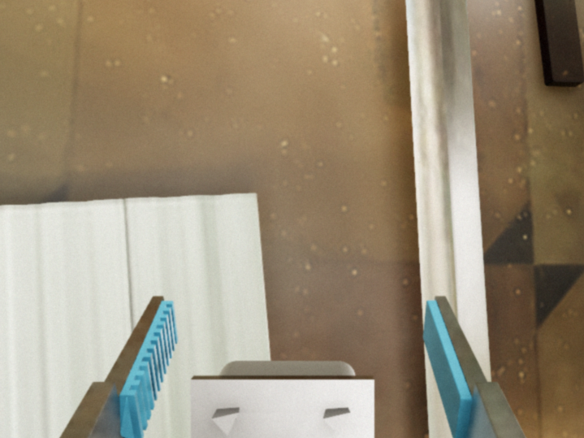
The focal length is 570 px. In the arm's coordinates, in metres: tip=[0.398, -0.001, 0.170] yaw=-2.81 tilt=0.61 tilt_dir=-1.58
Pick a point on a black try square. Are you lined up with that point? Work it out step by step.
Black try square: at (566, 46)
Spot straight below the gripper: (255, 313)
Offset right in the picture ≈ 0.230 m
Offset up in the picture ≈ 0.192 m
Picture right, in the arm's axes = (cos(yaw), sin(yaw)) = (cos(-2.81), sin(-2.81)) = (-0.946, -0.326)
Picture up, in the arm's axes = (-sin(yaw), cos(yaw)) = (0.326, -0.946)
Move = offset right × picture right + offset up × picture up = 0.230 × (-0.946, -0.326) + 0.192 × (0.326, -0.946) = (-0.155, -0.257) m
Goal = tip + move = (0.398, -0.001) + (-0.155, -0.257) = (0.243, -0.258) m
Length of the move = √((-0.155)² + (-0.257)²) = 0.300 m
Lined up (within 0.02 m)? 0.300 ≥ 0.02, so no
